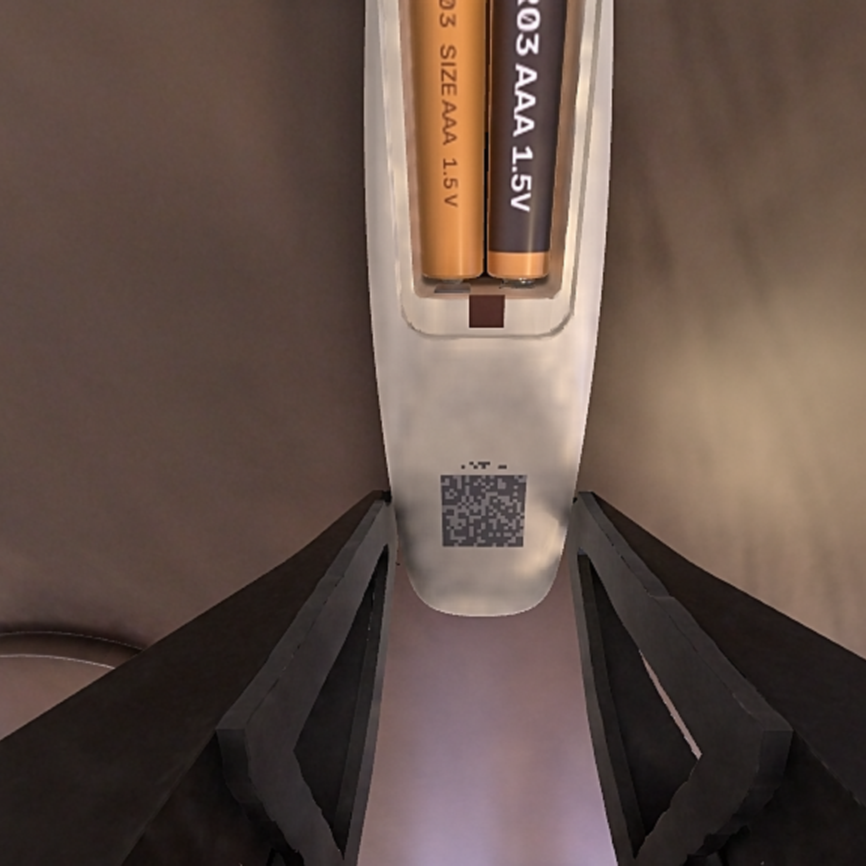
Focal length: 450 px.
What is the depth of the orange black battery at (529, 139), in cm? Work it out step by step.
Real span ≈ 1.0 cm
Opposite edges: (488, 139), (559, 140)
Span in the image = √((559 - 488)² + (140 - 139)²) = 71 px
Depth = focal length · real span / span in the image = 450 · 1.0 / 71 = 6.3 cm
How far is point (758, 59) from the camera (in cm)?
8.6
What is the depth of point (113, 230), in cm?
10.1
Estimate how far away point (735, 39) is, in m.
0.085
